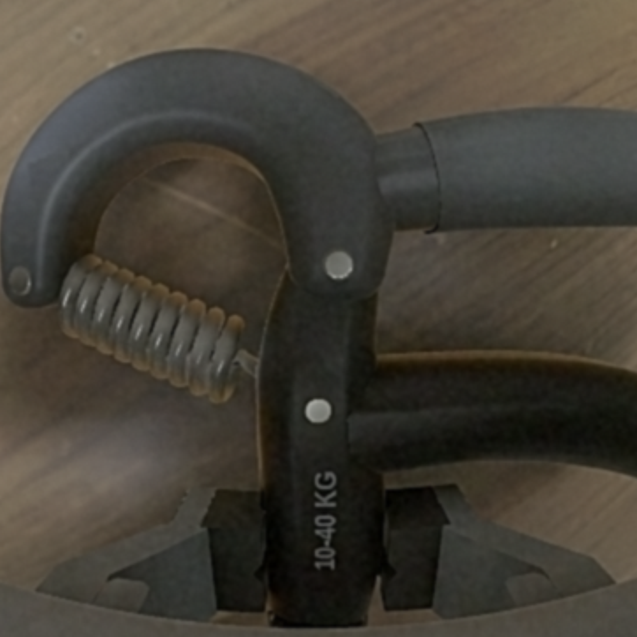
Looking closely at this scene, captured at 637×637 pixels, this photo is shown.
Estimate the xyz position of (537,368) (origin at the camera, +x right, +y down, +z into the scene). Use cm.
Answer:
(3.4, 0.9, 7.1)

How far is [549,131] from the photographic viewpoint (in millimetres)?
64

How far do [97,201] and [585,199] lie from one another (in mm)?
81

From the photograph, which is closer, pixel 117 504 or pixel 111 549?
pixel 111 549

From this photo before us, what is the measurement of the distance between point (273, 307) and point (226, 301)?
4.7cm

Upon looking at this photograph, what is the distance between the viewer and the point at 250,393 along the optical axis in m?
0.119

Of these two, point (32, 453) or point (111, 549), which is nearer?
point (111, 549)

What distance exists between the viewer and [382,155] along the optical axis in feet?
0.215

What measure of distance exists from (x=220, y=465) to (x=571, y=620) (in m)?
0.100

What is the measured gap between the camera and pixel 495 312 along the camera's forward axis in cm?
12.1

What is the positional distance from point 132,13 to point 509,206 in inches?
4.27

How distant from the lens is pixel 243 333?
11.7cm

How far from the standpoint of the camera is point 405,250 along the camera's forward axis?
0.118 m

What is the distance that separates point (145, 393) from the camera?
0.386 ft

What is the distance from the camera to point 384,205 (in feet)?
0.218

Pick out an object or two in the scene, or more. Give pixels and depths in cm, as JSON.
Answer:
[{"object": "hand grip exerciser", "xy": [307, 168], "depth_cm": 6.5}]

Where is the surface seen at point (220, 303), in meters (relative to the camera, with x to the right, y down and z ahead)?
(-0.024, -0.003, 0.116)

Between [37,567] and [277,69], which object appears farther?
[37,567]
